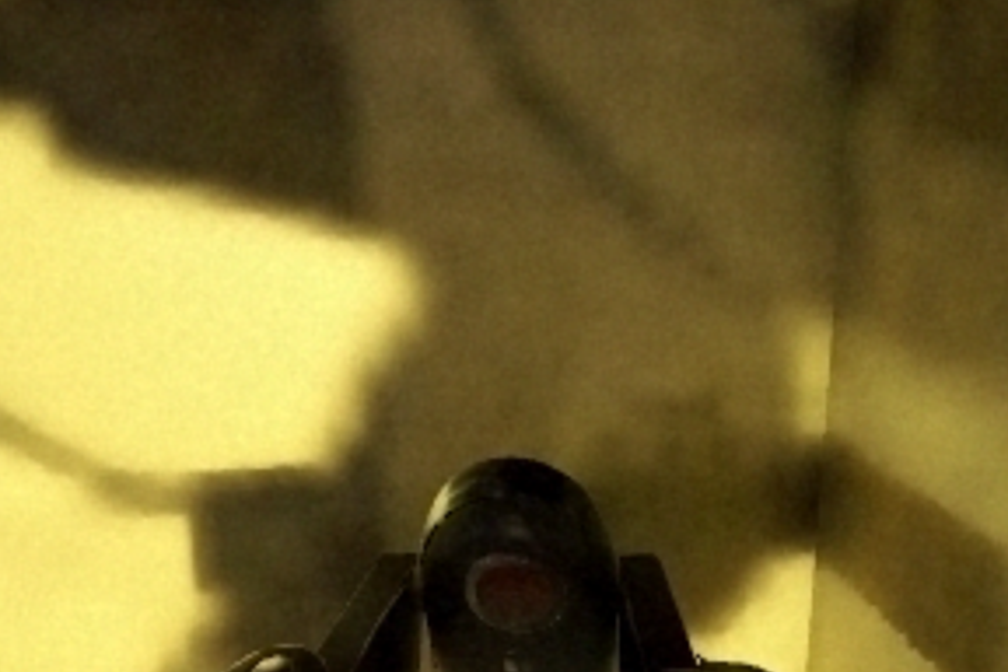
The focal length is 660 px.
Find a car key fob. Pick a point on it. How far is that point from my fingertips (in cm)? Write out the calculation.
Where the fingertips would meet: pixel (522, 605), depth ~ 11.3 cm
Car key fob: pixel (533, 551), depth ~ 9.7 cm
Forward = object depth - fingertip depth = 9.7 - 11.3 = -1.6 cm
Right of the fingertips ~ 0.3 cm
Down from the fingertips ~ -1.6 cm
Straight-line distance = sqrt(forward**2 + right**2 + down**2) = sqrt((-1.6)**2 + 0.3**2 + (-1.6)**2) = 2.3 cm
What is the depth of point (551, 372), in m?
0.139
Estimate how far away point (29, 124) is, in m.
0.116
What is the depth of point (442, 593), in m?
0.101
